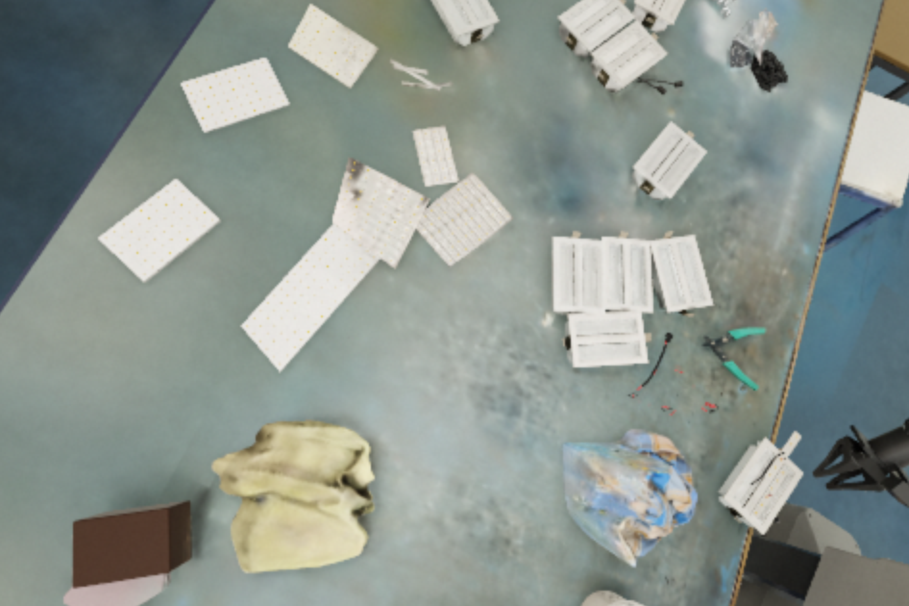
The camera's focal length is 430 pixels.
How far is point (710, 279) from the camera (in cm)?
93.7
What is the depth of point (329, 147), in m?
0.862
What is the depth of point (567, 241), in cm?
86.1
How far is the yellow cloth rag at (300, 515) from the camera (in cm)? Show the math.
Real size ≈ 24.6 cm
Edges: (284, 421), (309, 567)
Size in the image = sqrt((309 - 284)^2 + (567 - 421)^2) = 148 px
Depth = focal length * real size / size in the image = 430 * 24.6 / 148 = 71.5 cm
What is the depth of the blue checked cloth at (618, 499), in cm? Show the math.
Real size ≈ 22.1 cm
Edges: (569, 510), (691, 485)
Size in the image = sqrt((691 - 569)^2 + (510 - 485)^2) = 125 px
Depth = focal length * real size / size in the image = 430 * 22.1 / 125 = 76.0 cm
